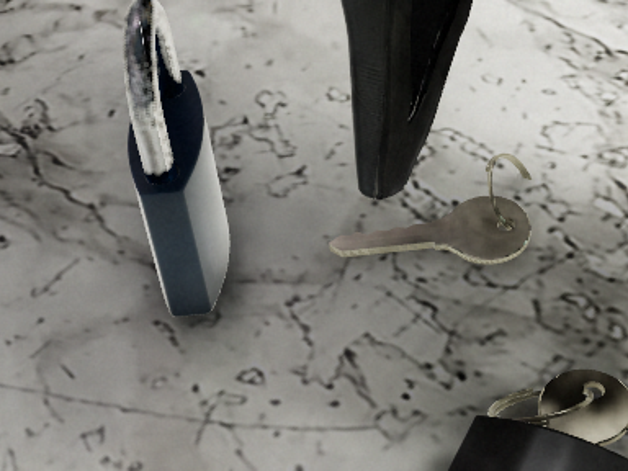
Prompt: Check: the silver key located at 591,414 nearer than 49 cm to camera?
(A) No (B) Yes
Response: B

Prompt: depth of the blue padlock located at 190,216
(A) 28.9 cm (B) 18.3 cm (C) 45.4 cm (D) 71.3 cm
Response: A

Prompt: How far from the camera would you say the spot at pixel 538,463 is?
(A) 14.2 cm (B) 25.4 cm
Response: B

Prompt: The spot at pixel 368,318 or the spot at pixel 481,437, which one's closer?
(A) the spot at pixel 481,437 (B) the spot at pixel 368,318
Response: A

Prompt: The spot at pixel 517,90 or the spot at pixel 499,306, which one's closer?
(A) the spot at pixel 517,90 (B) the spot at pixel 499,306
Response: B

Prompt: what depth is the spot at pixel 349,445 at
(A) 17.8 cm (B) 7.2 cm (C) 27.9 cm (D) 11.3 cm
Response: C

